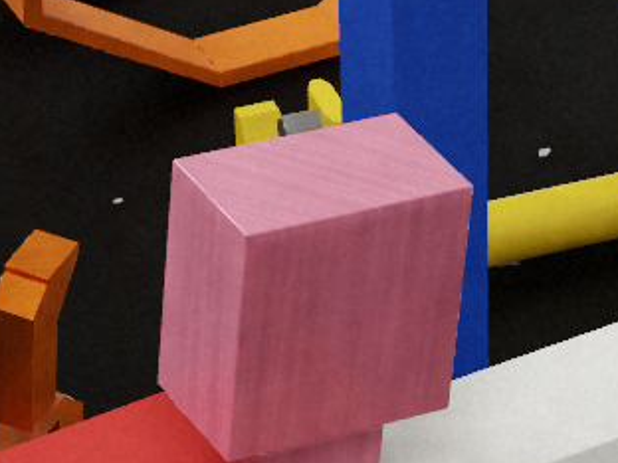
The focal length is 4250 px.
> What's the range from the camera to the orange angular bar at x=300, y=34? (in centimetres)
It's 85.7 cm away.
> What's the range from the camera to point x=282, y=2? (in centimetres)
It's 87.6 cm away.
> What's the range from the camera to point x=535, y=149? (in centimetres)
It's 82.8 cm away.
